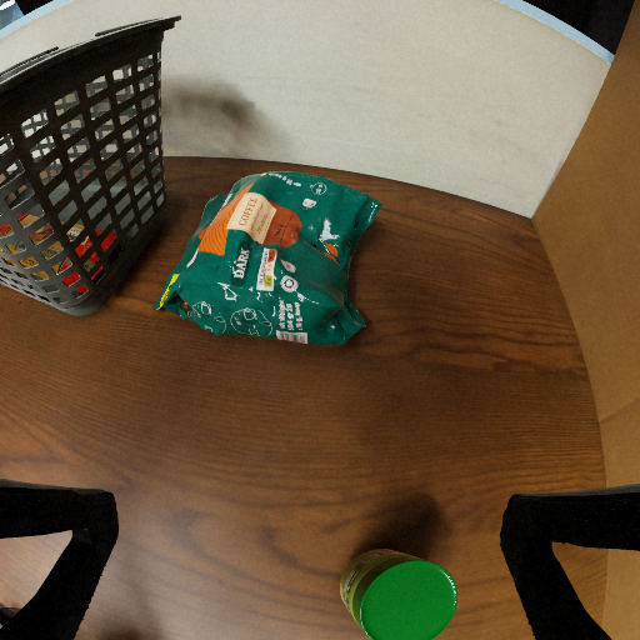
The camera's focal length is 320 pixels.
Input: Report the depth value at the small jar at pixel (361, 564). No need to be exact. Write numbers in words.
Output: nineteen centimetres
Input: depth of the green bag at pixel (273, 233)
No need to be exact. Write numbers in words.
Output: thirty-three centimetres
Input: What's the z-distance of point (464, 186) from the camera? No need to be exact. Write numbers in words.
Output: fifty-one centimetres
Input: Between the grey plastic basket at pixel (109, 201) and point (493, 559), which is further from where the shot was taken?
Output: the grey plastic basket at pixel (109, 201)
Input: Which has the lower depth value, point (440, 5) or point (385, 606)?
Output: point (385, 606)
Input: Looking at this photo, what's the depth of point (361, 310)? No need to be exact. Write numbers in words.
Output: thirty-six centimetres
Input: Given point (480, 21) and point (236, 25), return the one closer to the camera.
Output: point (480, 21)
